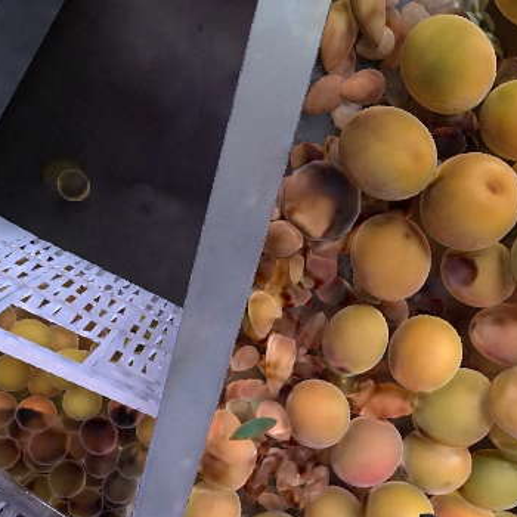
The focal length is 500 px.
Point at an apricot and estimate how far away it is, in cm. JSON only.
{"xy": [464, 73], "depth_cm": 19.4}
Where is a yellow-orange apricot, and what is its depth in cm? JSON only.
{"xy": [514, 115], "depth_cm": 21.0}
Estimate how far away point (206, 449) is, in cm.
27.4
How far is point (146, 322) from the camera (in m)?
0.60
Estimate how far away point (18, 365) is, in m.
0.50
